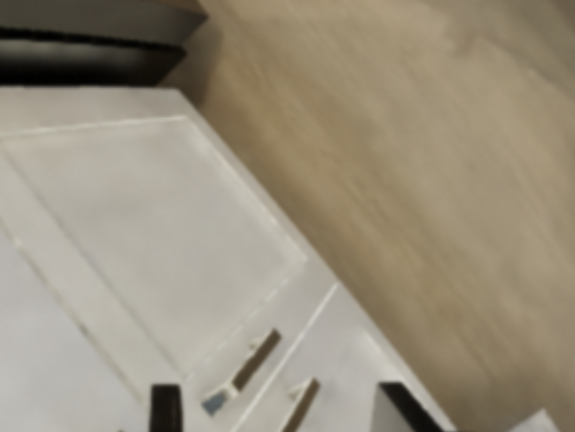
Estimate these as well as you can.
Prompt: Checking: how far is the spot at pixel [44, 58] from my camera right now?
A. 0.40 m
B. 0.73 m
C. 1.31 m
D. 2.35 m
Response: B.

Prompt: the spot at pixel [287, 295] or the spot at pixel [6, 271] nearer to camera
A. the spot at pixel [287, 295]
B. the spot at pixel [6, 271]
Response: B.

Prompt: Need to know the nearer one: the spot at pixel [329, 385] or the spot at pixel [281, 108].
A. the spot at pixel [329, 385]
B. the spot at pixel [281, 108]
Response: A.

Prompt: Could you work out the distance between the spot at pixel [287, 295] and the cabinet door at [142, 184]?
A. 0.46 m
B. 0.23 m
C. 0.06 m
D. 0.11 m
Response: B.

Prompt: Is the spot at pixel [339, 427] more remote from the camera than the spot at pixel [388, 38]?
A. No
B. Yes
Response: A.

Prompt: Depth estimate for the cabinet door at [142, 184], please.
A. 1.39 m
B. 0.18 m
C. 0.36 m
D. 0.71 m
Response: D.

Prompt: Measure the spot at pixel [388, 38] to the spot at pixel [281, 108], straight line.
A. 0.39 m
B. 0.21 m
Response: B.

